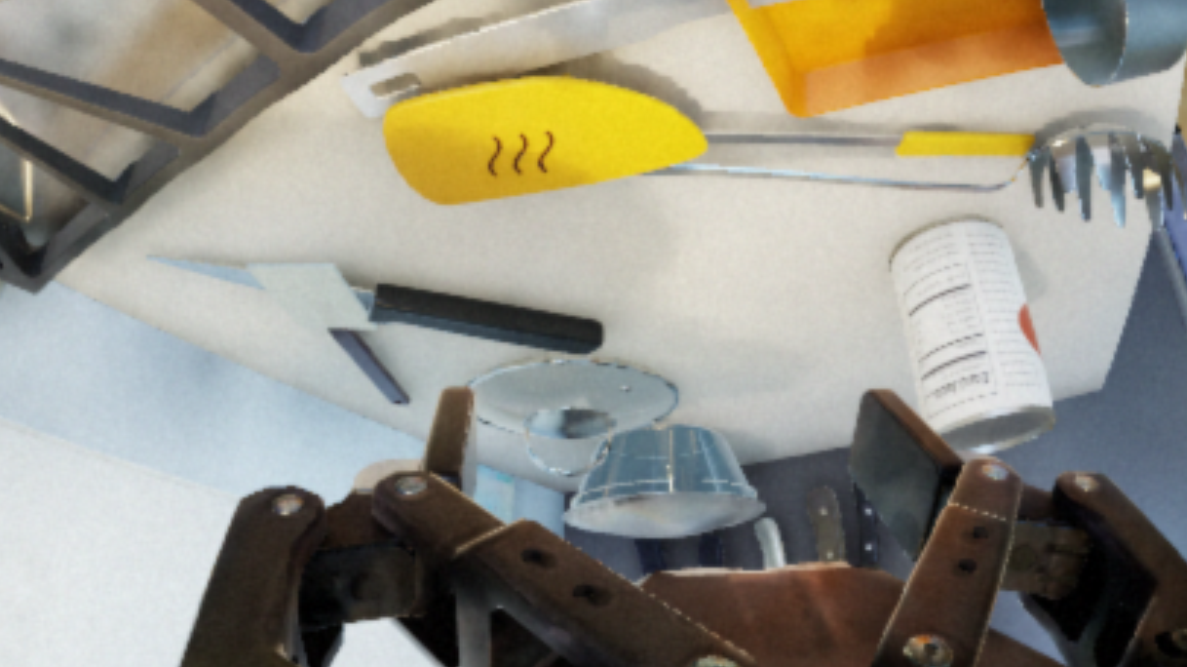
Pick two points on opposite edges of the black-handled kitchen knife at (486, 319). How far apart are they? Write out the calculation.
Real span ≈ 15.2 cm
Opposite edges: (360, 300), (604, 337)
Span in pixels = √((604 − 360)² + (337 − 300)²) = 247 px
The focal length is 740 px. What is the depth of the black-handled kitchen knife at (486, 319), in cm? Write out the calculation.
Distance = focal length × real span / span in pixels = 740 × 15.2 / 247 = 45.5 cm
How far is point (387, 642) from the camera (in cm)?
63.1
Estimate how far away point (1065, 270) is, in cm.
38.4
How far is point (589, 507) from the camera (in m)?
0.629
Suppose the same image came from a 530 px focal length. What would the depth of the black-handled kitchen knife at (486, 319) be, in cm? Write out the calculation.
Distance = focal length × real span / span in pixels = 530 × 15.2 / 247 = 32.6 cm
